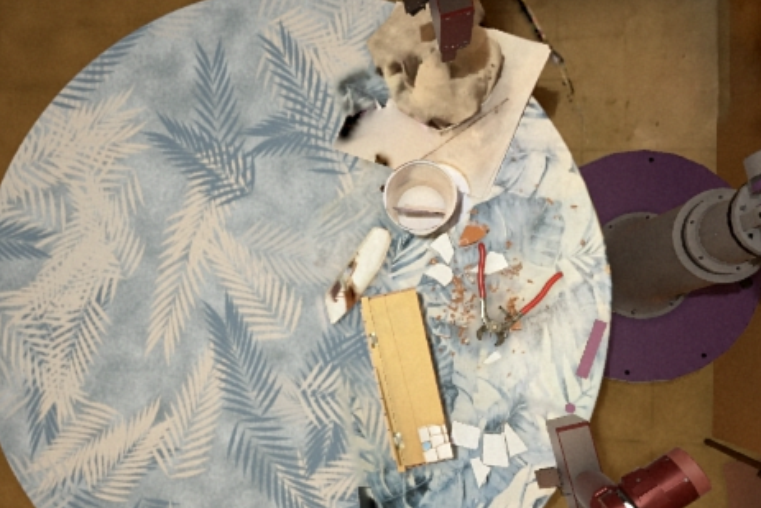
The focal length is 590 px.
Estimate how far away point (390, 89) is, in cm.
106.0
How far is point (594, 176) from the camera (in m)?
1.44
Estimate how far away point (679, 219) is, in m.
1.01
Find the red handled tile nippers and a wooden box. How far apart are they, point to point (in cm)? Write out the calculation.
Red handled tile nippers: pixel (493, 326), depth ~ 101.0 cm
Wooden box: pixel (410, 447), depth ~ 93.5 cm
Difference across the image ~ 24.1 cm
Depth difference = 101.0 - 93.5 = 7.5 cm
Distance = sqrt(difference across the image**2 + depth difference**2) = sqrt(24.1**2 + 7.5**2) = 25.2 cm
